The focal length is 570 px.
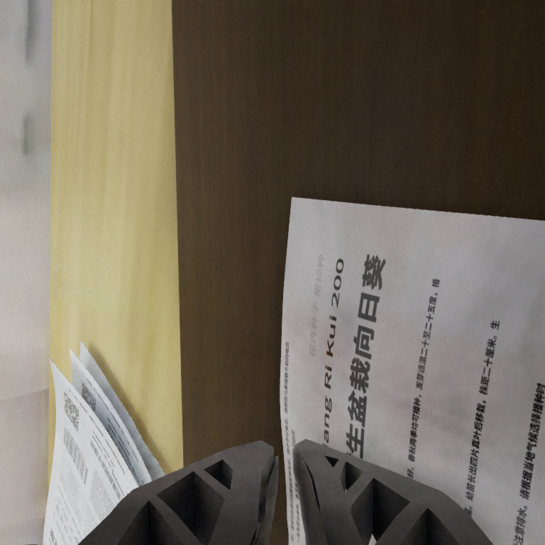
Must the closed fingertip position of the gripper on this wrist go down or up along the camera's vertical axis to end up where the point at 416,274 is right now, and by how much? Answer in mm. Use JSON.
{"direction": "up", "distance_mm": 41}

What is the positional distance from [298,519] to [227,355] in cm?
5.4

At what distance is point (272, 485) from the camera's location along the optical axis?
0.364ft

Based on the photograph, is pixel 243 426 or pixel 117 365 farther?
pixel 117 365

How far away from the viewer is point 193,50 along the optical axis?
7.31 inches

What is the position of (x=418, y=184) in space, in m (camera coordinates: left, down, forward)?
(-0.030, -0.018, 0.120)

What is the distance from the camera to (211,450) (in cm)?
20.2

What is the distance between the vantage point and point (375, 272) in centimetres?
12.7

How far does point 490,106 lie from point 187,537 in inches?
3.47

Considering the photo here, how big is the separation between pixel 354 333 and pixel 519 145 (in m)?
0.053

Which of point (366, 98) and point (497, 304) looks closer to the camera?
point (497, 304)

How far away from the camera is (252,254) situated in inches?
6.69

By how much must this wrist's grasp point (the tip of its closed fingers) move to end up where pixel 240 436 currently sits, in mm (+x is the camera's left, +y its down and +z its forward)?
(13, 12, 61)

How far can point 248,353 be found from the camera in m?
0.177

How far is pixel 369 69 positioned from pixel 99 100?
0.199 m

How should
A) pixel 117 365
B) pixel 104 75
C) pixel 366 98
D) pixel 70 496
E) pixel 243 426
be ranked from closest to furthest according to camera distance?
pixel 366 98
pixel 243 426
pixel 104 75
pixel 117 365
pixel 70 496

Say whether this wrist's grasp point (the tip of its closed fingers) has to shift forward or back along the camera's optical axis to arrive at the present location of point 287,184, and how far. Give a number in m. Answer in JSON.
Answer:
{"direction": "forward", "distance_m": 0.029}

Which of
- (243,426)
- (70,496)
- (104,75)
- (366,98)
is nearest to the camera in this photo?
(366,98)

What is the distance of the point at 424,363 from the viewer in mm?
116

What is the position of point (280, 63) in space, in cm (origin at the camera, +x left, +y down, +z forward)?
(-0.2, -5.5, 15.1)

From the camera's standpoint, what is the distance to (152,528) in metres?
0.086

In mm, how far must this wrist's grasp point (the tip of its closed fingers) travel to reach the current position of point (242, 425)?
61

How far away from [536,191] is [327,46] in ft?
0.209

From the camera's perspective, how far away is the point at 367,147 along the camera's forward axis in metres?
0.130

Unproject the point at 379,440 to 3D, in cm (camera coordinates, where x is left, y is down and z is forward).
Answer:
(-2.4, 3.7, 12.6)

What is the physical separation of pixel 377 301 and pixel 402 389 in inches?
0.77

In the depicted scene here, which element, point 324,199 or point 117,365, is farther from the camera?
point 117,365
